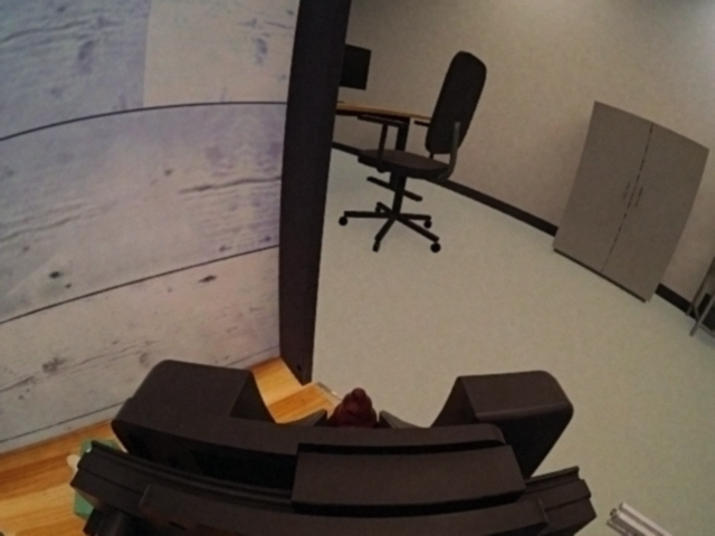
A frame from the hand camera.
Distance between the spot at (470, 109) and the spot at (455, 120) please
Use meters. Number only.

0.19

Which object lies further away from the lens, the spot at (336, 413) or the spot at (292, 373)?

spot at (292, 373)

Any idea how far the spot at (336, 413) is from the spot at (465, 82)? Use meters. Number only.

1.64

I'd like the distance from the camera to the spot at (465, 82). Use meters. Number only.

1.33

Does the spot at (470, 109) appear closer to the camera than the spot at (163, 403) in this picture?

no

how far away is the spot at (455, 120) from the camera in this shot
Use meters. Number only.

1.48

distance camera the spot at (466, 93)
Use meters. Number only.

1.41

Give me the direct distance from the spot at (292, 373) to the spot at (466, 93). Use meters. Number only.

1.62

